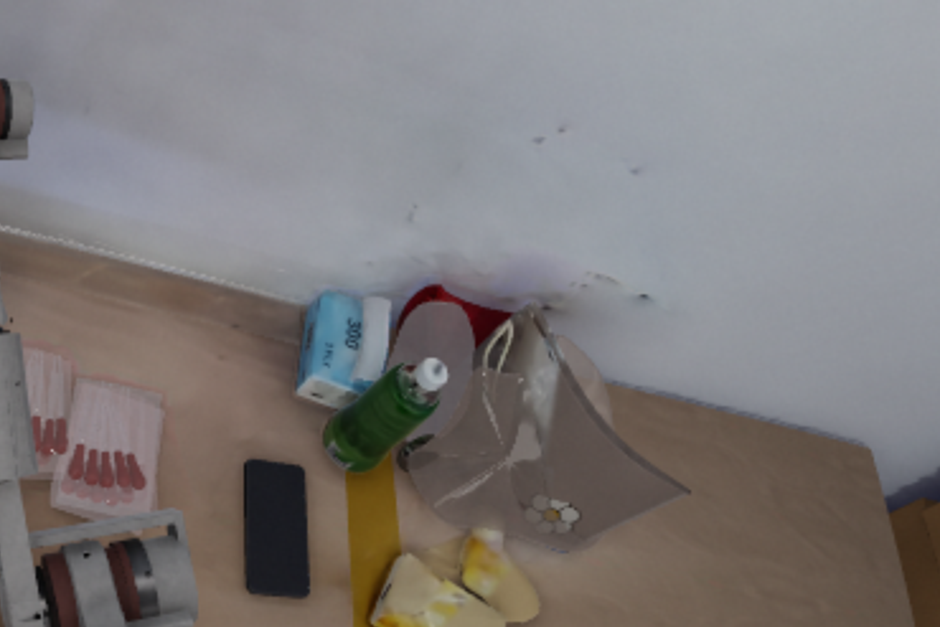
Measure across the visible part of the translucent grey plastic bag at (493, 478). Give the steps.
Real size ≈ 13.8 cm
Endpoints: (432, 510), (540, 455)
Size in the image = √((540 - 432)² + (510 - 455)²) = 121 px
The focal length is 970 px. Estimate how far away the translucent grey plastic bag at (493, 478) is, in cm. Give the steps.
Distance from the camera = focal length × real size / size in the image = 970 × 13.8 / 121 = 110.6 cm
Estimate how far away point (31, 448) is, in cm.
61.0
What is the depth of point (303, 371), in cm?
107.5
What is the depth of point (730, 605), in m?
1.291
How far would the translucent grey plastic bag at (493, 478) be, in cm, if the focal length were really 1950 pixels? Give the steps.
Distance from the camera = focal length × real size / size in the image = 1950 × 13.8 / 121 = 222.4 cm
